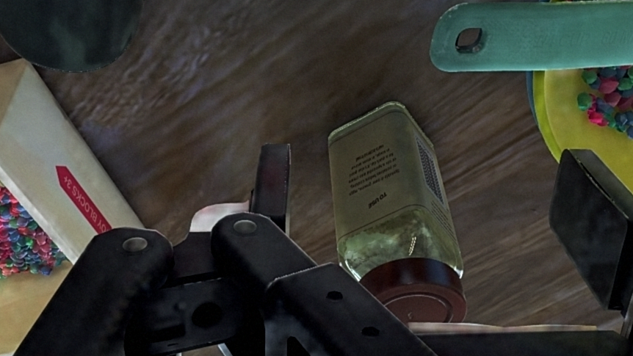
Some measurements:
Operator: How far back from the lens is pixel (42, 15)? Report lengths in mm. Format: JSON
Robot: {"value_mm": 232}
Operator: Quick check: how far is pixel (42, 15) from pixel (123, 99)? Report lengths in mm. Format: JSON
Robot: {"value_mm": 89}
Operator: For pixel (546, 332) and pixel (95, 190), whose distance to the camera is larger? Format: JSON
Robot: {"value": "pixel (95, 190)"}
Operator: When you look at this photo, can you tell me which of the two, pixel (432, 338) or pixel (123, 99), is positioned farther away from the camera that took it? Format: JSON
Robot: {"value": "pixel (123, 99)"}
